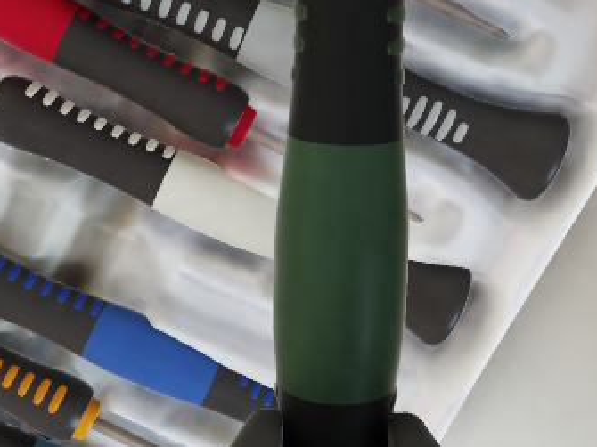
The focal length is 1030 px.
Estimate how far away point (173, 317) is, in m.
0.208
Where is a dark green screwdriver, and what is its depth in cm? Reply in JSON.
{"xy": [353, 301], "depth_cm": 9.7}
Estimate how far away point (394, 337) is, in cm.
10.1
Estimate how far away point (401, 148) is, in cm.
9.8
